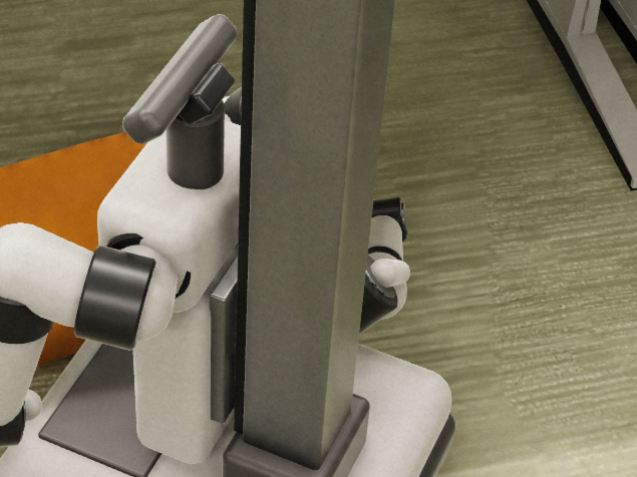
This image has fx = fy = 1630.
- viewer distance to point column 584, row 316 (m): 2.4
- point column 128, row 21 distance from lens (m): 2.9
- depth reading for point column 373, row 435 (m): 2.0
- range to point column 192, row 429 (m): 1.9
